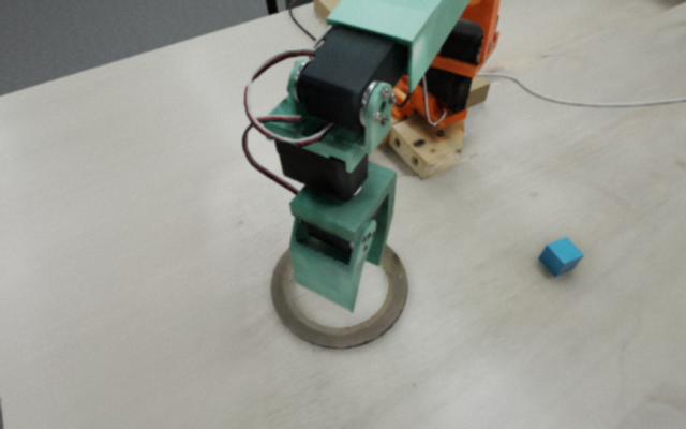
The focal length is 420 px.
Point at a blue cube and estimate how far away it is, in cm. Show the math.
Pixel: (561, 251)
Edges: (547, 269), (573, 244)
Span in pixels = √((573 − 547)² + (269 − 244)²) = 36 px
Actual span ≈ 2.7 cm
Depth = focal length × actual span / span in pixels = 420 × 2.7 / 36 = 31.5 cm
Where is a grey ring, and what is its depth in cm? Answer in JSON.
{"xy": [399, 276], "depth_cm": 32.7}
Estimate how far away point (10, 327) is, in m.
0.31
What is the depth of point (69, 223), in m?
0.37
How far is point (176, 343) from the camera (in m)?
0.30
